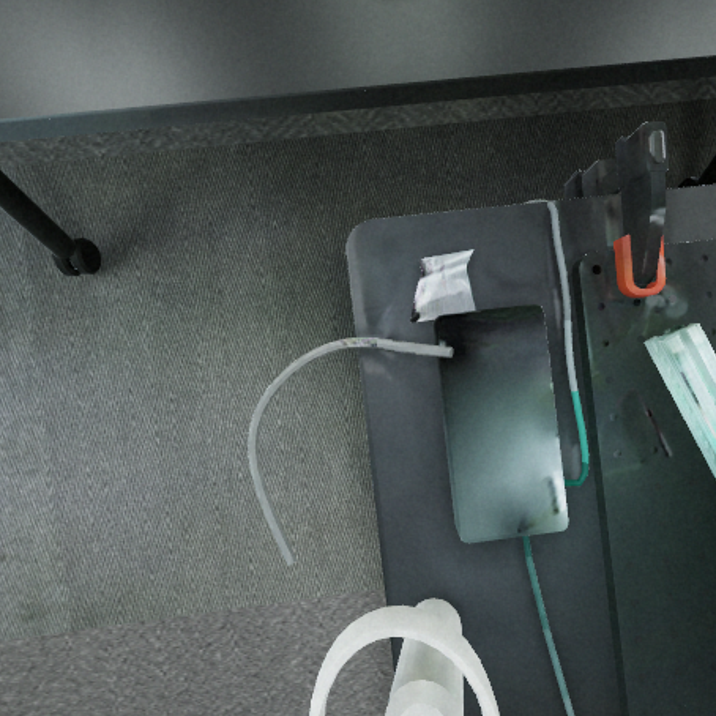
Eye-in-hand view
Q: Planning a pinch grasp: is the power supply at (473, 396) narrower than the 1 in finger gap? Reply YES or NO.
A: NO.
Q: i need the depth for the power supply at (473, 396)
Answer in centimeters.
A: I'd estimate 29.3 cm.
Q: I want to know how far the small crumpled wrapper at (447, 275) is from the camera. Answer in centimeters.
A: Its depth is about 31.1 cm.
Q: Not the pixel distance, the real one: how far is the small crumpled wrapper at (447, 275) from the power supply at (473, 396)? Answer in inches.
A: roughly 3.3 in
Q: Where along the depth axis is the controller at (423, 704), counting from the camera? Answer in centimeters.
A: Maybe 20.2 cm.
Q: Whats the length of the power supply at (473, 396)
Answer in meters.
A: 0.148 m.
